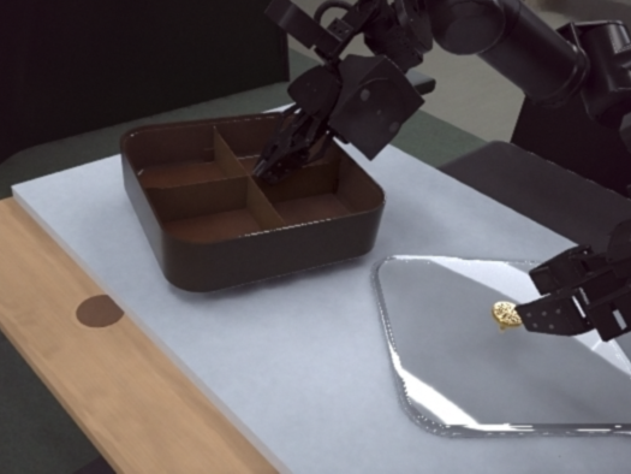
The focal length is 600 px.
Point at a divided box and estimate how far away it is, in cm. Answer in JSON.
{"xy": [174, 175], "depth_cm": 77.4}
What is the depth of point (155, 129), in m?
0.75
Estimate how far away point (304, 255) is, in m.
0.65
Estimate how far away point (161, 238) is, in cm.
59.1
